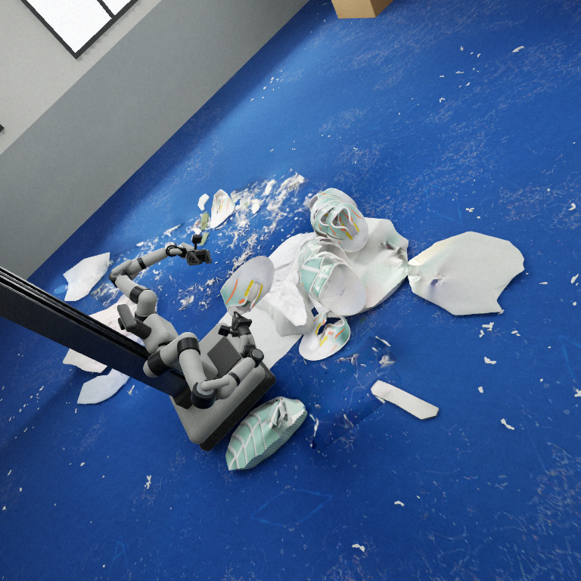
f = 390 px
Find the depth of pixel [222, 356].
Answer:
196 centimeters
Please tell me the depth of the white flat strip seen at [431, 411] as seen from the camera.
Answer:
152 centimeters
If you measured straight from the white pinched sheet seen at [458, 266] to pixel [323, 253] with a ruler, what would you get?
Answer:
61 centimeters
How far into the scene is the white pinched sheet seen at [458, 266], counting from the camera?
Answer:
175 centimeters
